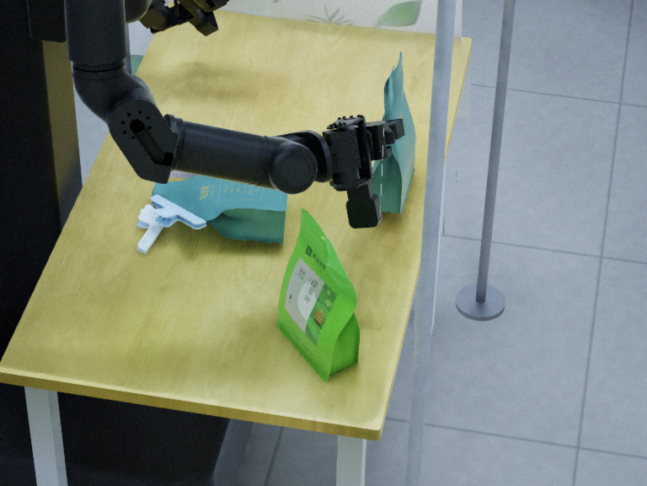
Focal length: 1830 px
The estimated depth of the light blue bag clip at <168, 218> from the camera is 3.0 meters.
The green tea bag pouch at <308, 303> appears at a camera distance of 2.8 meters.
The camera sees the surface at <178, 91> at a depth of 3.4 meters.
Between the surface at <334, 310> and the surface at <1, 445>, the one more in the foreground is the surface at <334, 310>.
